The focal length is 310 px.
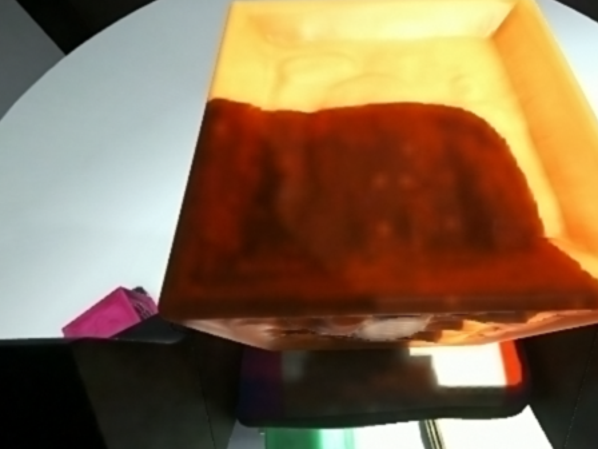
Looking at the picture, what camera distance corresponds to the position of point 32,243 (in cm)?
40.7

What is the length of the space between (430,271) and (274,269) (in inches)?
0.67

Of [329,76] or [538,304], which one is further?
[329,76]

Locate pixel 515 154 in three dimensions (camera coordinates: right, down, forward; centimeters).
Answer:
(3.0, -1.0, 3.9)

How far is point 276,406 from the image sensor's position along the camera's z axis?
0.079m

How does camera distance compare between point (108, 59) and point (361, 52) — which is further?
point (108, 59)

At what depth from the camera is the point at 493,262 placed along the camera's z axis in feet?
0.105

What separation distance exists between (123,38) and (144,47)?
5.0cm

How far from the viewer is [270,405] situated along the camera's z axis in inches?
3.14

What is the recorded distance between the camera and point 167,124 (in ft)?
1.507

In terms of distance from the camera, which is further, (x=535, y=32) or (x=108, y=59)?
(x=108, y=59)

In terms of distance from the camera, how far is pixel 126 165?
438mm

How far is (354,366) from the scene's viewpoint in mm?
79

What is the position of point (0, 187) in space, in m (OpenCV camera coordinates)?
(-0.367, -0.050, 0.448)

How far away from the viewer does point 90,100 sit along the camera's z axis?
0.498 m

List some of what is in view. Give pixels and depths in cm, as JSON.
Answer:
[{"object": "orange block", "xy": [450, 166], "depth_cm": 3.9}]

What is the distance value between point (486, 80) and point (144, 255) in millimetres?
392

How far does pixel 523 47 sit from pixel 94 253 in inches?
17.21
